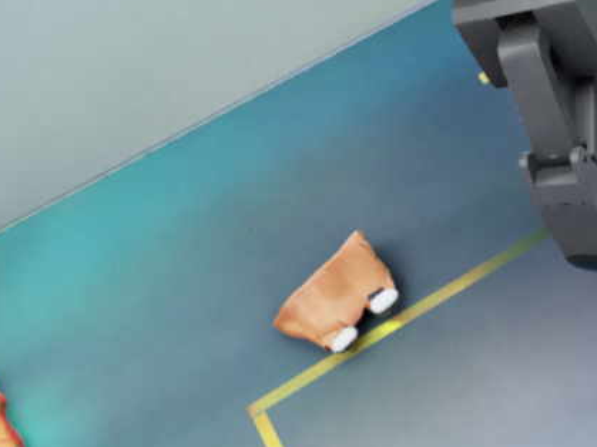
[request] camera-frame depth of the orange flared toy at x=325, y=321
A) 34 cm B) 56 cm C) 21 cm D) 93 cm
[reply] B
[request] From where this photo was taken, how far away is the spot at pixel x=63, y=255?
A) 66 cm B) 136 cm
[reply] A
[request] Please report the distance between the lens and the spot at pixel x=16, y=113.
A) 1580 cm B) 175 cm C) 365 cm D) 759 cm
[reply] B
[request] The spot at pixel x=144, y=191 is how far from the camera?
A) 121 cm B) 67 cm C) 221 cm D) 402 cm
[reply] B
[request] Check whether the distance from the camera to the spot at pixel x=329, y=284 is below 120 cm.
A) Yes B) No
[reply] A
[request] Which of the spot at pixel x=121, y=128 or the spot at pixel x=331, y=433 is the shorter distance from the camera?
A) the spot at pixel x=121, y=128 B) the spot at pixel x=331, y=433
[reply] B
